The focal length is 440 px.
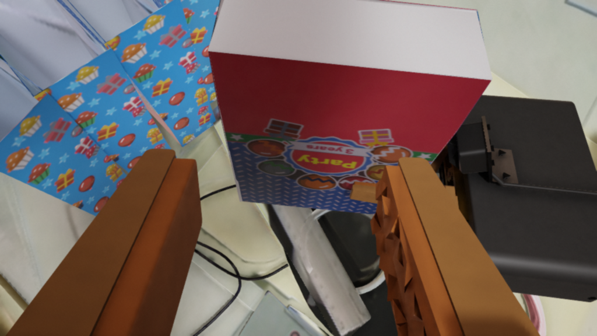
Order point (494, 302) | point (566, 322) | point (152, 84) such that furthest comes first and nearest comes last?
point (566, 322)
point (152, 84)
point (494, 302)

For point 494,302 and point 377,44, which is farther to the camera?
point 377,44

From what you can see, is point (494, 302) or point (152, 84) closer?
point (494, 302)

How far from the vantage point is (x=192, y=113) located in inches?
16.77

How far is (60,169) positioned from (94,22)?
175mm

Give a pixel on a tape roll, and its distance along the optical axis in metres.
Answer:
[313, 216], 0.416 metres

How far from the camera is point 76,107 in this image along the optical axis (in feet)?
1.000

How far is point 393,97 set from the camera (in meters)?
0.207

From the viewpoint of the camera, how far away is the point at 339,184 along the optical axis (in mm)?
308

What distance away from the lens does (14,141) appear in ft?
0.892

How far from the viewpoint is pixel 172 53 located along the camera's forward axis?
0.340 metres

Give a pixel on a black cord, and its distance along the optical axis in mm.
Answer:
(218, 314), 399 mm

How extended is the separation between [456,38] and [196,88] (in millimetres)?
258

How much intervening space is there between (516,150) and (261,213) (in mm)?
239

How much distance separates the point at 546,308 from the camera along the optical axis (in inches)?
16.09

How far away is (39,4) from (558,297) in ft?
1.479

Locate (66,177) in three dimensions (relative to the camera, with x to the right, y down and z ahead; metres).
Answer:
(-0.177, 0.007, 0.335)

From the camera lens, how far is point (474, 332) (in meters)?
0.039

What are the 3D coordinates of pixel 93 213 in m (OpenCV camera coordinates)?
(-0.185, 0.041, 0.396)
